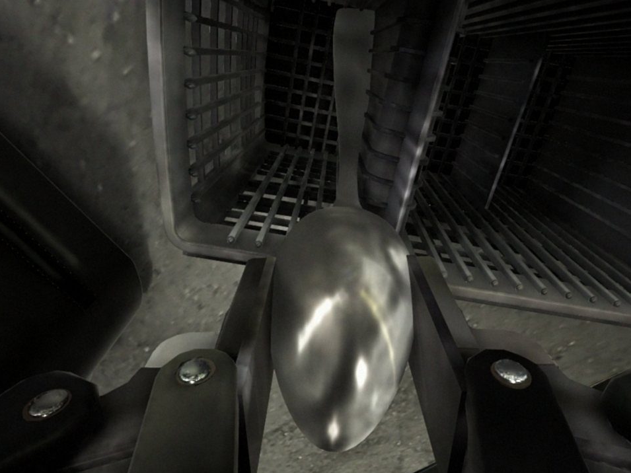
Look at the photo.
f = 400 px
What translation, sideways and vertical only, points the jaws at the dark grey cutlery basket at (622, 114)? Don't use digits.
Right one hundred twelve millimetres; up thirty-six millimetres
